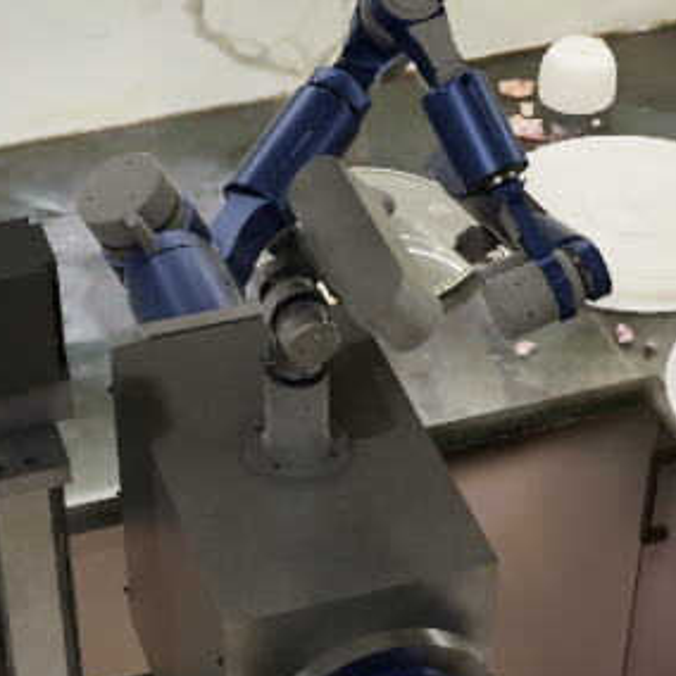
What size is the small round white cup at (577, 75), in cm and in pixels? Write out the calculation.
True size ≈ 8.7 cm
Edges: (577, 36), (577, 113)
Size in pixels = 113 - 36 = 77 px
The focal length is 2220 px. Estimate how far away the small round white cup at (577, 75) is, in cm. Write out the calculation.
Distance = focal length · true size / size in pixels = 2220 · 8.7 / 77 = 250.8 cm
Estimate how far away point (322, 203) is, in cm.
137.2
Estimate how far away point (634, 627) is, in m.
2.31
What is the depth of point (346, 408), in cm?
148.1
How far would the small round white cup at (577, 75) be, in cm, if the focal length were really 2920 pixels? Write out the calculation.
Distance = focal length · true size / size in pixels = 2920 · 8.7 / 77 = 329.9 cm
